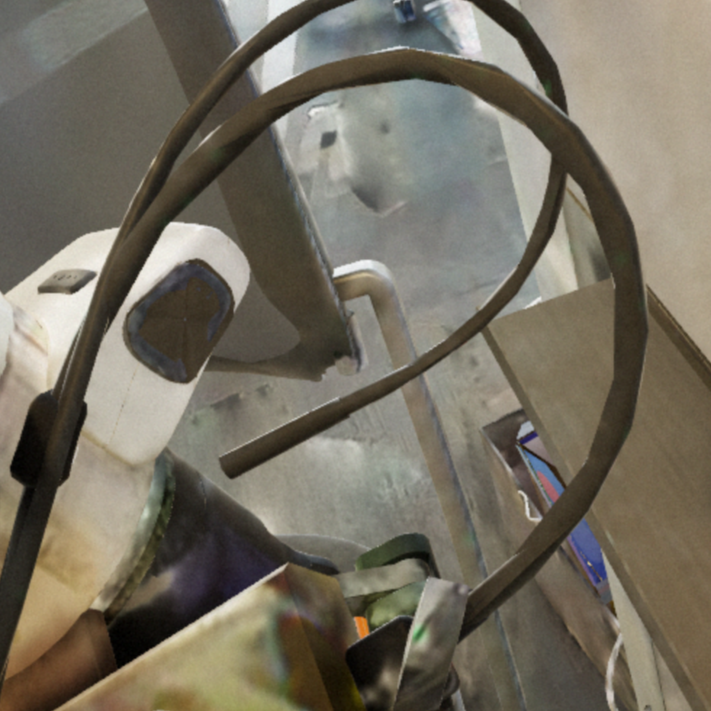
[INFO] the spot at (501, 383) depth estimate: 179.8 cm.
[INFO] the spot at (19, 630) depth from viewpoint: 23.6 cm.
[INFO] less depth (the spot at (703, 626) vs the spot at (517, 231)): The spot at (703, 626).
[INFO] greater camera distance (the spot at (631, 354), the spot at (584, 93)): The spot at (584, 93).
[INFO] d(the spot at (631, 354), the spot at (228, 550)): 14.5 cm.
